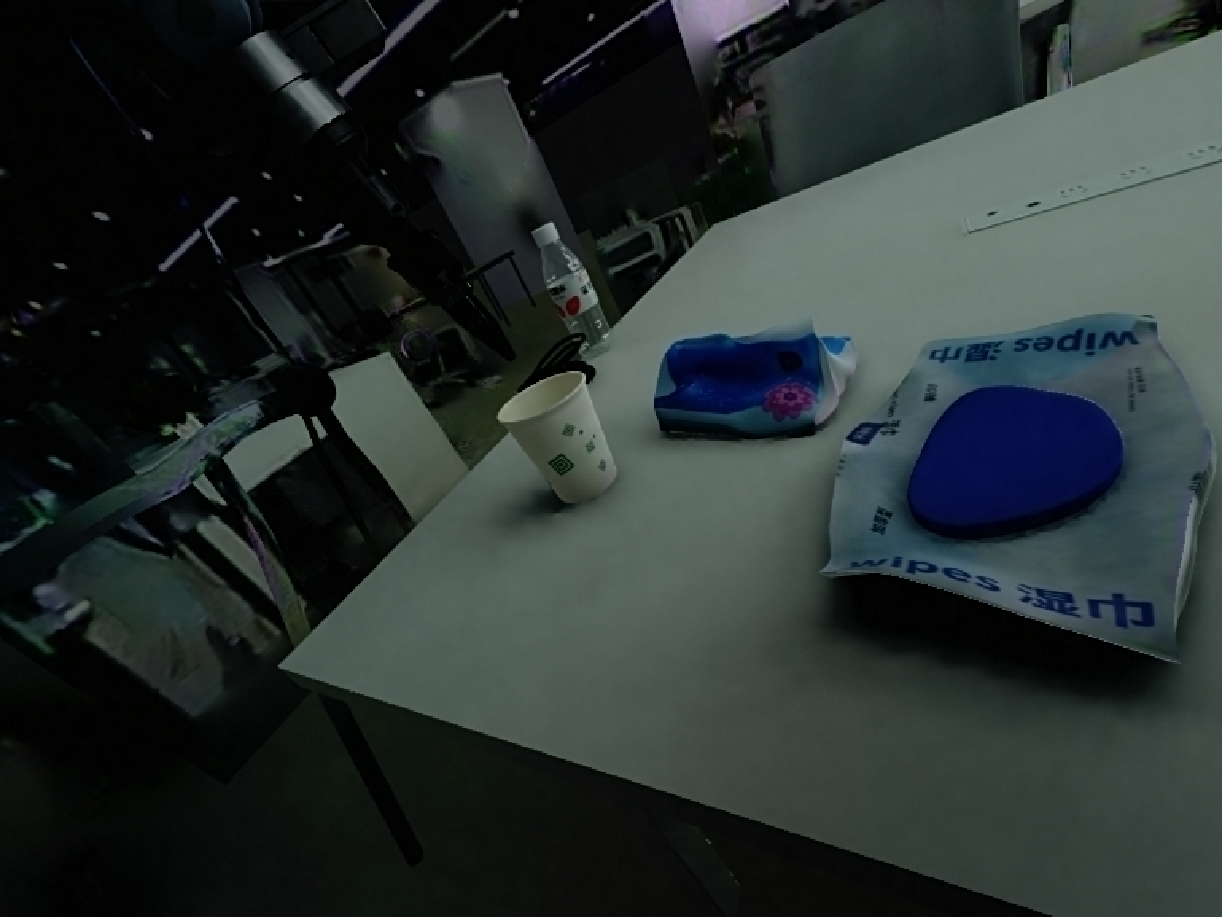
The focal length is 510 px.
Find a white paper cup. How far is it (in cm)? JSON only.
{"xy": [572, 464], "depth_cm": 37.4}
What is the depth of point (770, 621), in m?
0.23
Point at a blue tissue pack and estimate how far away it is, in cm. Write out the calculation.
Location: (718, 371)
Edges: (654, 403), (858, 360)
Span in the image = √((858 - 654)² + (403 - 360)²) = 208 px
True span ≈ 15.6 cm
Distance from the camera = focal length · true span / span in the image = 510 · 15.6 / 208 = 38.2 cm
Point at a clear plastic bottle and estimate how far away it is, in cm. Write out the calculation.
Location: (568, 293)
Edges: (548, 243), (602, 351)
Span in the image = √((602 - 548)² + (351 - 243)²) = 121 px
True span ≈ 15.4 cm
Distance from the camera = focal length · true span / span in the image = 510 · 15.4 / 121 = 64.9 cm
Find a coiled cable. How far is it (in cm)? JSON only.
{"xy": [579, 365], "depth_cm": 68.5}
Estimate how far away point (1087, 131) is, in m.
0.62
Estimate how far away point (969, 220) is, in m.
0.53
